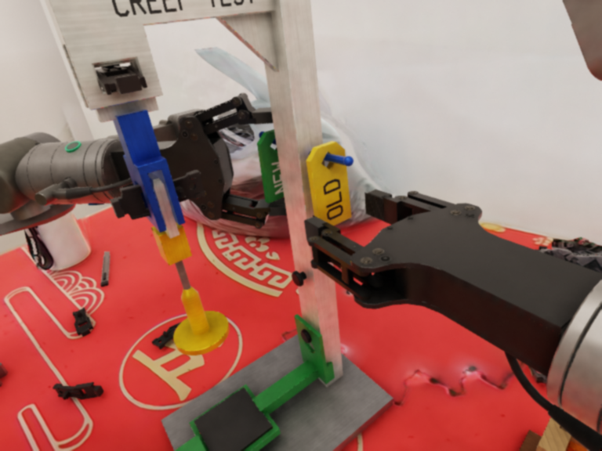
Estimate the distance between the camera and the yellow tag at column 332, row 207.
26.3 cm
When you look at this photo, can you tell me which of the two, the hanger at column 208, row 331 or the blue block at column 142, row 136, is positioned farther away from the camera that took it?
the hanger
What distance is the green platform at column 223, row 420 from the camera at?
33.0 cm
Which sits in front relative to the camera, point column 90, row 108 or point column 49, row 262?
point column 90, row 108
